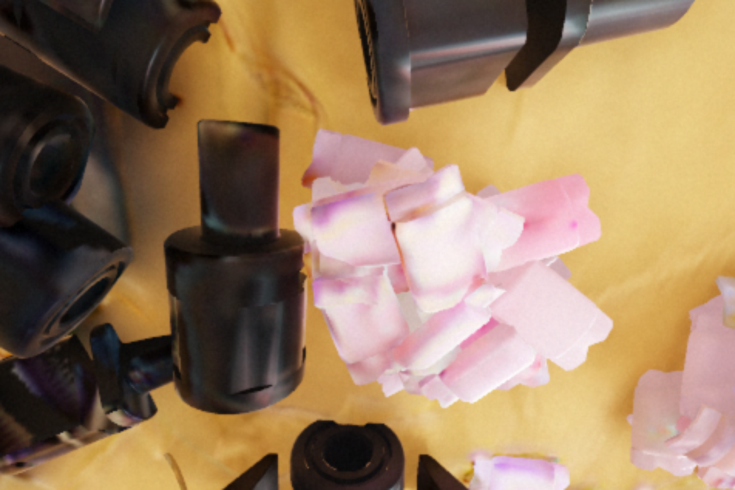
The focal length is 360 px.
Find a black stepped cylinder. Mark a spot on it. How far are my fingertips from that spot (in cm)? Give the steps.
Where the fingertips would meet: pixel (348, 474), depth ≈ 10.1 cm
Black stepped cylinder: pixel (249, 257), depth ≈ 6.0 cm
Forward = object depth - fingertip depth = 6.0 - 10.1 = -4.1 cm
Right of the fingertips ≈ -1.6 cm
Down from the fingertips ≈ -6.2 cm
Total distance = sqrt(forward^2 + right^2 + down^2) = sqrt((-4.1)^2 + (-1.6)^2 + (-6.2)^2) = 7.6 cm
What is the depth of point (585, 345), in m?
0.066
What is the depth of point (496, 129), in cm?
7.5
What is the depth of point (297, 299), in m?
0.069
